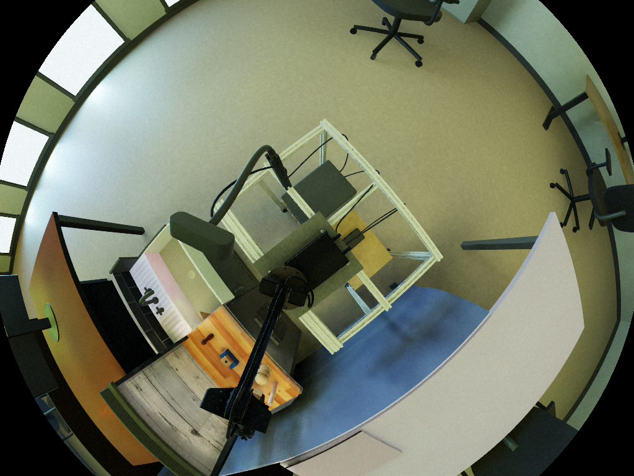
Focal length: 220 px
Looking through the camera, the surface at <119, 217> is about 1.211 meters away.
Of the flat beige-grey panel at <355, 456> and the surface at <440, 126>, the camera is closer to the flat beige-grey panel at <355, 456>.
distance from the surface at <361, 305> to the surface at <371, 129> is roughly 1.030 meters
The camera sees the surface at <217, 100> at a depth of 1.245 meters.
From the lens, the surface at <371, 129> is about 1.220 meters away.
